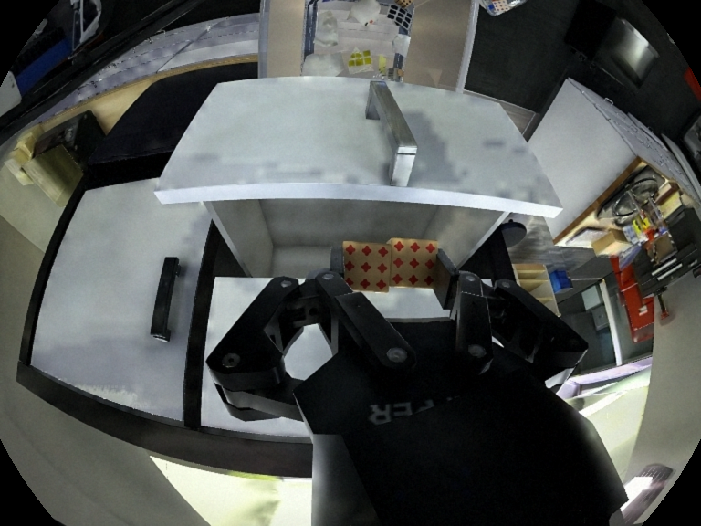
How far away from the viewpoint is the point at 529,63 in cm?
107.1

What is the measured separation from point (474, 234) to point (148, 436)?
0.441 metres

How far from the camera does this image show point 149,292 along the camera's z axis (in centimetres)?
26.0

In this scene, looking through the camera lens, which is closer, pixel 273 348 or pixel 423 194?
pixel 273 348

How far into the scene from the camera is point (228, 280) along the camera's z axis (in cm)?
27.9

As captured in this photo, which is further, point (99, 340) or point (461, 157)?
point (99, 340)

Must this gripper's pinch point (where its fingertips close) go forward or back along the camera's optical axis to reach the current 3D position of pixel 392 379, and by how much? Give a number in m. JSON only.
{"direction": "back", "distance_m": 0.102}

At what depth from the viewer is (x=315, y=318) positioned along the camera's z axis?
12.1cm

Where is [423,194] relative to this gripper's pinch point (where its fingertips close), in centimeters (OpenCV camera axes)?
(2.7, -4.4, 0.2)

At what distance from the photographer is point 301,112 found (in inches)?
7.84

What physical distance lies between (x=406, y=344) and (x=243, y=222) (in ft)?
0.984

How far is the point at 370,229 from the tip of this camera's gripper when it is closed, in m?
0.310

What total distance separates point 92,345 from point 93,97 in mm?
843

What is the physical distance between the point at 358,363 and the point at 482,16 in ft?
5.585

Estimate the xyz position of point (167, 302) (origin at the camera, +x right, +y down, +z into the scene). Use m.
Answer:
(-0.189, 0.041, 0.233)

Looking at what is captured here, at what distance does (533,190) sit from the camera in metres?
0.184

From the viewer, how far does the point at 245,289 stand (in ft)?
0.905

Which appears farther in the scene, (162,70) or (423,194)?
(162,70)

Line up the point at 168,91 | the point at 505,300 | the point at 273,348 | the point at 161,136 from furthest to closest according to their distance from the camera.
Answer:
1. the point at 168,91
2. the point at 161,136
3. the point at 505,300
4. the point at 273,348

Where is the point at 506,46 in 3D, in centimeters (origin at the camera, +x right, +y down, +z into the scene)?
(89.3, -124.4, 101.0)

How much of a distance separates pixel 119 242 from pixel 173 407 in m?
0.244

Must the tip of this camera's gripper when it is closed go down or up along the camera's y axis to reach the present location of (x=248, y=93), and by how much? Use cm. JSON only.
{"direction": "up", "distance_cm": 16.2}

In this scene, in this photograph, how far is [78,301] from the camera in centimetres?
23.9

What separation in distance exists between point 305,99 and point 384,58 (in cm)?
44.0

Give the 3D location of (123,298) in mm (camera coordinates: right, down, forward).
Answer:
(-283, 44, 252)

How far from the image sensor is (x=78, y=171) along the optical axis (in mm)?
492

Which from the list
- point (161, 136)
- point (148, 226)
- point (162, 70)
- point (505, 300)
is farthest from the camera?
point (162, 70)
